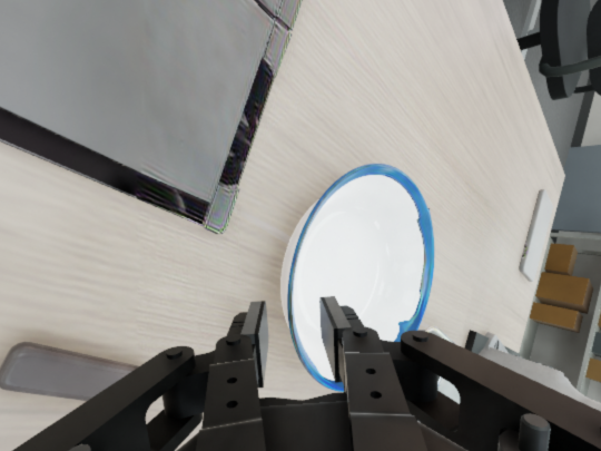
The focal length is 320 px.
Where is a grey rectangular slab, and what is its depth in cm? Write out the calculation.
Location: (540, 211)
Edges: (525, 278), (547, 192)
Size in the image = √((547 − 525)² + (278 − 192)²) = 89 px
Actual size ≈ 13.9 cm
Distance from the camera = focal length × actual size ÷ size in the image = 320 × 13.9 ÷ 89 = 50.0 cm
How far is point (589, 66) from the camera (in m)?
1.200
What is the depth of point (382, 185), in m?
0.211
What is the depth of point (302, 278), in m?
0.206
